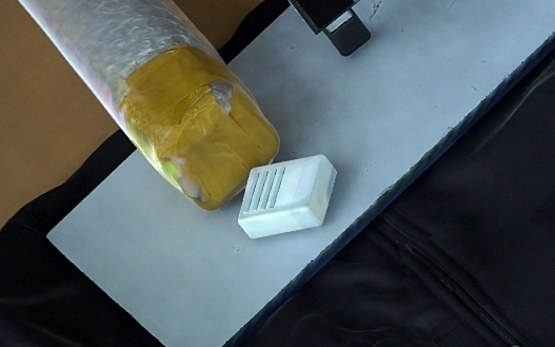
Measured from the camera, the point at (x=448, y=151) is 2.21 m away.
The small white block located at (x=274, y=195) sits 2.22 m from the camera.
A string stretched from the point at (x=448, y=151) to the small white block located at (x=274, y=195) would measure 0.10 m.
